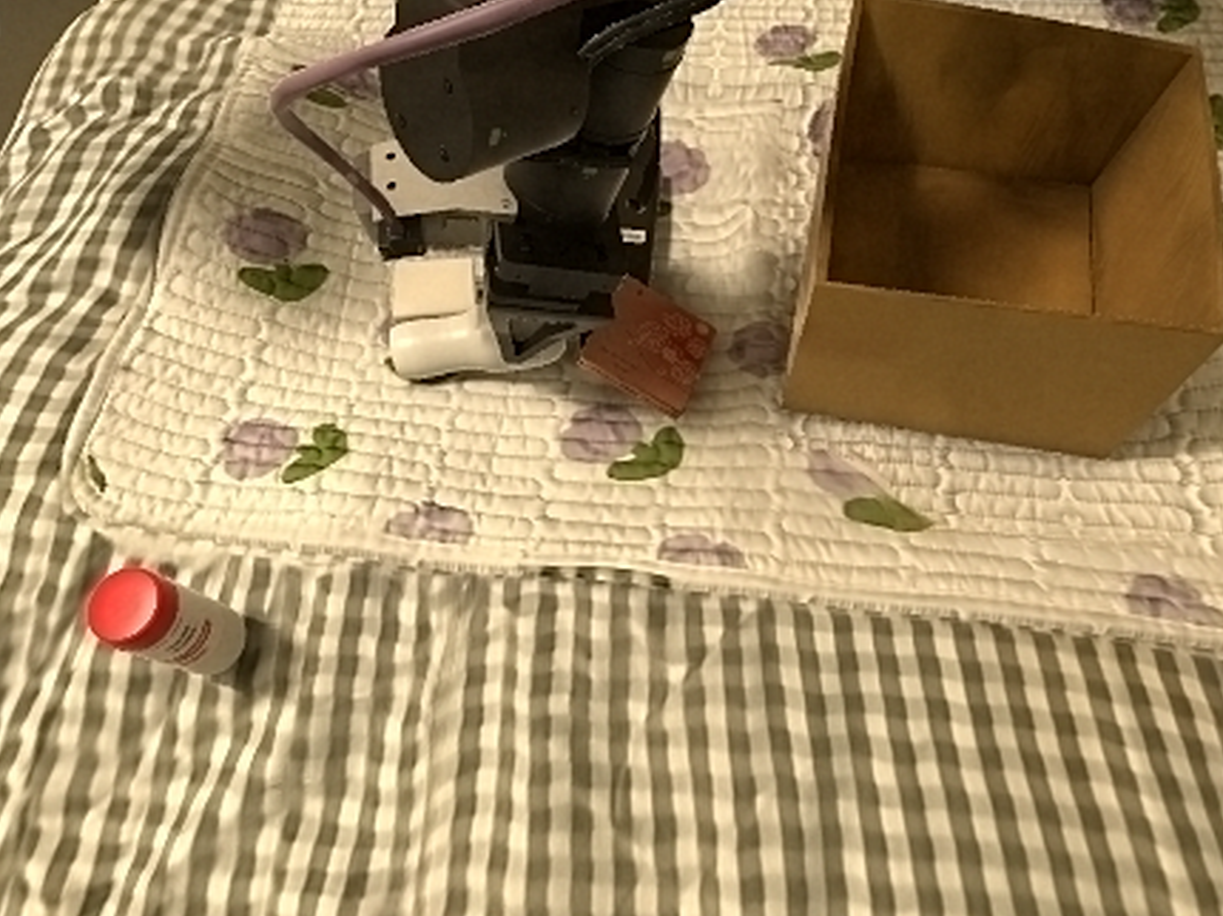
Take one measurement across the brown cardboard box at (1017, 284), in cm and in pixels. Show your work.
Actual size ≈ 24.4 cm
Opposite edges: (992, 443), (1060, 20)
Size in the image = √((1060 − 992)² + (443 − 20)²) = 428 px
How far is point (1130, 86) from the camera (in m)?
0.504
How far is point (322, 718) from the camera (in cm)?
43.2
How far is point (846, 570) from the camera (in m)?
0.445
